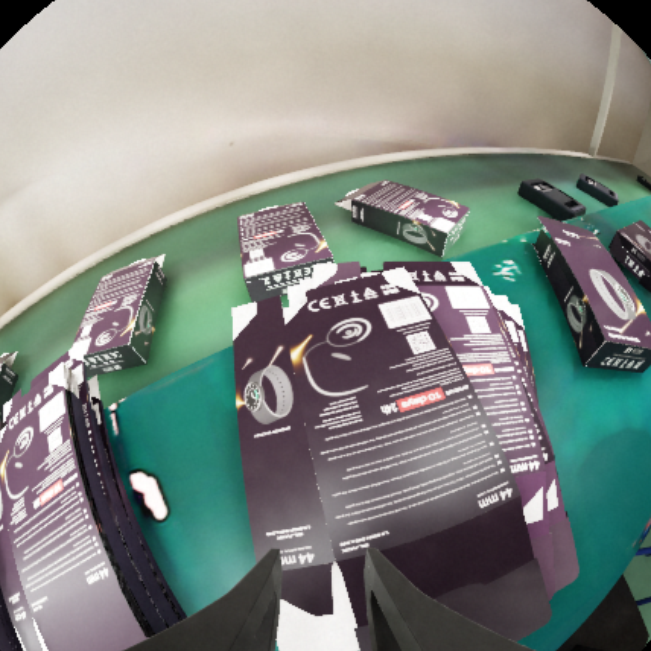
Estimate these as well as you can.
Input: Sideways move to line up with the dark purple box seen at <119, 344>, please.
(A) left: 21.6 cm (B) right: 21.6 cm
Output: (A) left: 21.6 cm
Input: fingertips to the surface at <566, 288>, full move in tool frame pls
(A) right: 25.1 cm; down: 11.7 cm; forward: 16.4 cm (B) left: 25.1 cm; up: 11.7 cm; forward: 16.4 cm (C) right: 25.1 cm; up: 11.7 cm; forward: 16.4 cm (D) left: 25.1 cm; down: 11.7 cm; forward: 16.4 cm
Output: (C) right: 25.1 cm; up: 11.7 cm; forward: 16.4 cm
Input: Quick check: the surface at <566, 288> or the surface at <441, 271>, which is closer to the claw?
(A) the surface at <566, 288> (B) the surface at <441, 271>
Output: (B) the surface at <441, 271>
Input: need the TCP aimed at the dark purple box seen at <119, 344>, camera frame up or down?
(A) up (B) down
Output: (A) up
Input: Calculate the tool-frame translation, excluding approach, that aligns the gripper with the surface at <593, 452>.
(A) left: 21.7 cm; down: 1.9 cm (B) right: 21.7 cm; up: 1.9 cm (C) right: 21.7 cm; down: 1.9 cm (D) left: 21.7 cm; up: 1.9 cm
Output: (C) right: 21.7 cm; down: 1.9 cm
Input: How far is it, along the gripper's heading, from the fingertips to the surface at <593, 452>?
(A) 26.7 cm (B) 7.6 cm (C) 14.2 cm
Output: (B) 7.6 cm
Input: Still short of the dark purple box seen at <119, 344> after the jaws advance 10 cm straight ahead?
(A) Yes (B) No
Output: (A) Yes
